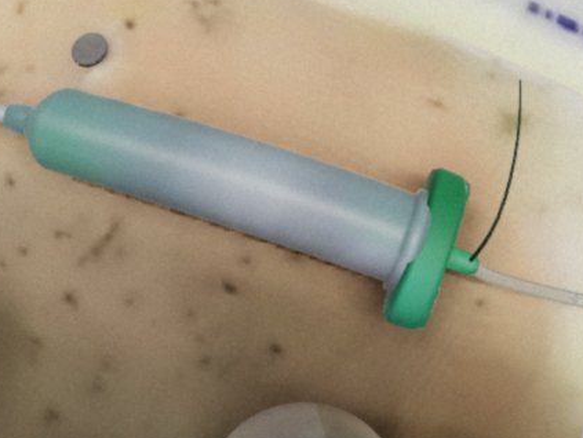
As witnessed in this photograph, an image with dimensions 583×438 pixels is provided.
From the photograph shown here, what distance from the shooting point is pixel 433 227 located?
154 millimetres

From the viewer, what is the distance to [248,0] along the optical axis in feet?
0.65

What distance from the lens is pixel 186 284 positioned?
181mm

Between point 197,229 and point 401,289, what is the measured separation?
2.62 inches

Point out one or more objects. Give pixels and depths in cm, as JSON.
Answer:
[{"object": "syringe", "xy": [150, 153], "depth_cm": 16.0}]

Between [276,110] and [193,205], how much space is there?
0.153 feet

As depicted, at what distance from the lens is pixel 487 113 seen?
191 mm

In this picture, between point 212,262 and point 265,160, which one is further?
point 212,262

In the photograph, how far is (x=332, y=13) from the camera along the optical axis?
0.20m

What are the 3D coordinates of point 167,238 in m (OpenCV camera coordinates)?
(-0.038, 0.006, 0.183)

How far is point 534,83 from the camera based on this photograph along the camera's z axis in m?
0.19

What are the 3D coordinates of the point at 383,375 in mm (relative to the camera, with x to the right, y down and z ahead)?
(28, 47, 175)

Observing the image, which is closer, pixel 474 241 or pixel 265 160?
pixel 265 160

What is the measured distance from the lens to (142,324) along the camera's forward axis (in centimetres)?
17.8

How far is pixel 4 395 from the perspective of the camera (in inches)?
6.85

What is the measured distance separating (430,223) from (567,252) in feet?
0.20

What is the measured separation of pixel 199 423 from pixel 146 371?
0.90 inches
